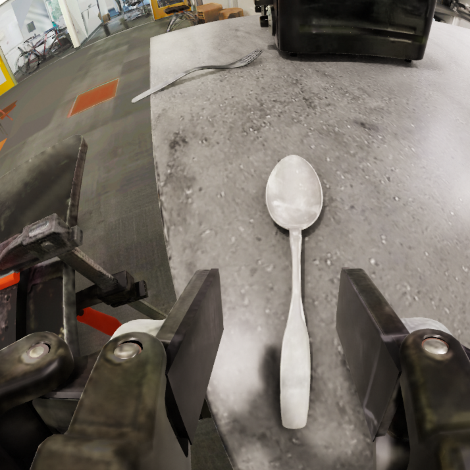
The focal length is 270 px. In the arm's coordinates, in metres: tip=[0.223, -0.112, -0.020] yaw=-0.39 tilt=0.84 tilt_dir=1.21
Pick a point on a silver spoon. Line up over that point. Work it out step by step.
Silver spoon: pixel (292, 205)
Where the gripper would land: (280, 337)
Error right in the picture ≈ 0.008 m
Error up in the picture ≈ 0.088 m
Picture right, in the arm's axes = (cos(yaw), sin(yaw)) = (cos(-0.39), sin(-0.39)) = (0.925, -0.380)
Picture up, in the arm's axes = (-sin(yaw), cos(yaw)) = (0.380, 0.925)
Move = error right × picture right + error up × picture up = 0.008 × (0.925, -0.380) + 0.088 × (0.380, 0.925) = (0.041, 0.078) m
Goal = tip + move = (0.223, -0.112) + (0.041, 0.078) = (0.264, -0.034) m
Length of the move = √(0.041² + 0.078²) = 0.088 m
Lined up to begin with (within 0.02 m)? 0.088 ≥ 0.02, so no
